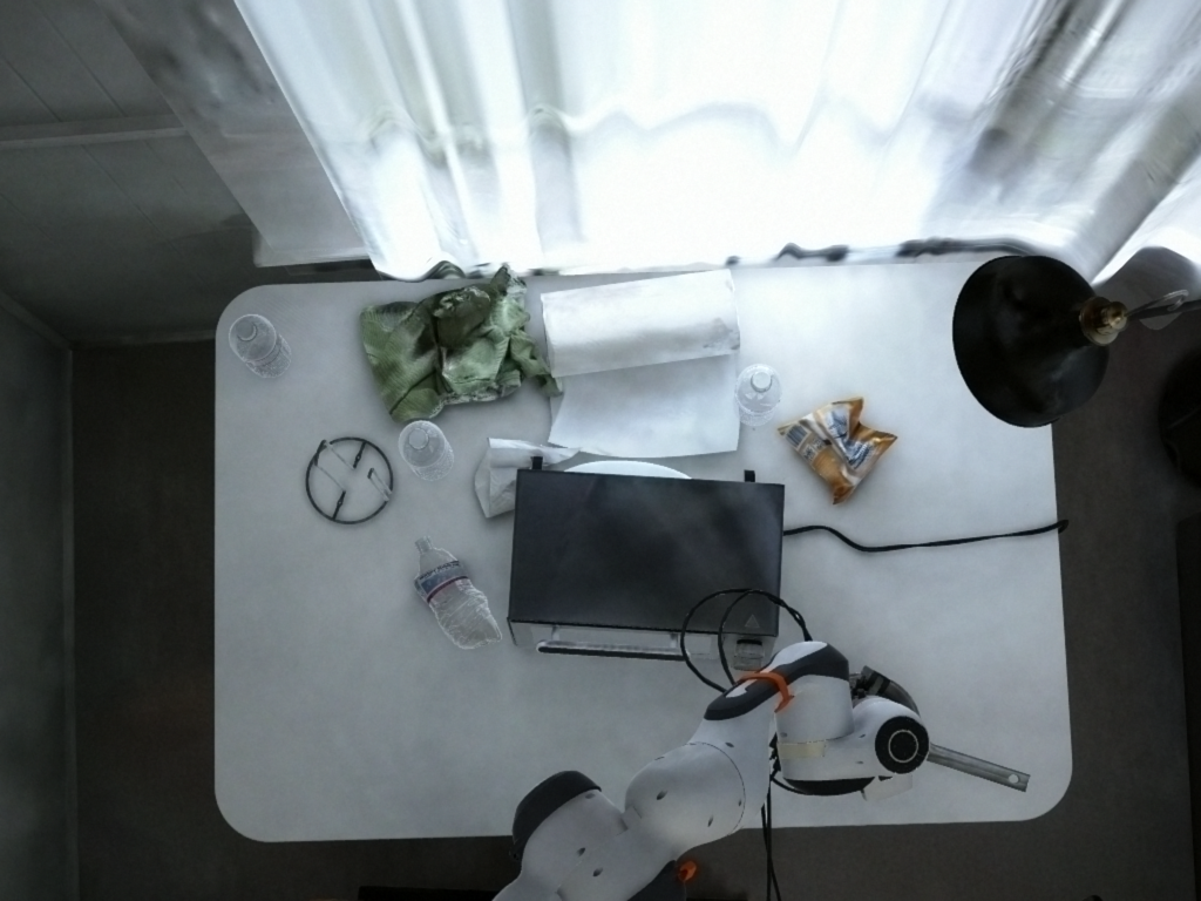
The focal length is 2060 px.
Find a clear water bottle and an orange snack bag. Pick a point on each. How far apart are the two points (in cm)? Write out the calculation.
Clear water bottle: at (421, 462), depth ≈ 279.2 cm
Orange snack bag: at (853, 454), depth ≈ 288.2 cm
Gap in the image plane ≈ 59.6 cm
Depth gap = 288.2 - 279.2 = 9.0 cm
Straight-line distance = √(gap in the image plane² + depth gap²) = √(59.6² + 9.0²) = 60.3 cm
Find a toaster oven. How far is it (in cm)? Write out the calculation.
Location: (576, 532)
Edges: (511, 552), (780, 569)
Size in pixels = √((780 - 511)² + (569 - 552)²) = 270 px
Real size ≈ 35.6 cm
Depth = focal length × real size / size in pixels = 2060 × 35.6 / 270 = 271.6 cm
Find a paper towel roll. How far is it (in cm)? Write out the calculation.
Location: (626, 357)
Edges: (550, 370), (734, 361)
Size in pixels = √((734 - 550)² + (370 - 361)²) = 184 px
Real size ≈ 27.5 cm
Depth = focal length × real size / size in pixels = 2060 × 27.5 / 184 = 307.9 cm
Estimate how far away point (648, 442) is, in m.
2.920
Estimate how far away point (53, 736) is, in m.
3.552
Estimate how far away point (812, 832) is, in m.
3.593
